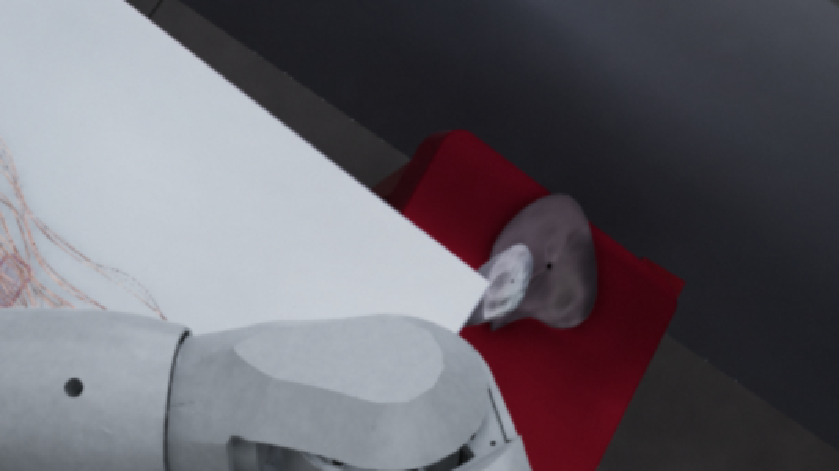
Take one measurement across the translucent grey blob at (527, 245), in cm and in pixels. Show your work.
Physical span ≈ 10.9 cm
Opposite edges: (526, 205), (531, 316)
Apparent span = √((531 - 526)² + (316 - 205)²) = 111 px
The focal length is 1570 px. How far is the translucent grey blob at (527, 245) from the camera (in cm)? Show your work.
Distance = focal length · physical span / apparent span = 1570 · 10.9 / 111 = 154.2 cm
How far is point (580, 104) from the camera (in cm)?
156.2
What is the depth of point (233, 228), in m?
1.208
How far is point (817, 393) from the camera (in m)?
1.887
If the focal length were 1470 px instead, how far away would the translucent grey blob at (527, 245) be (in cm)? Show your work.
Distance = focal length · physical span / apparent span = 1470 · 10.9 / 111 = 144.4 cm
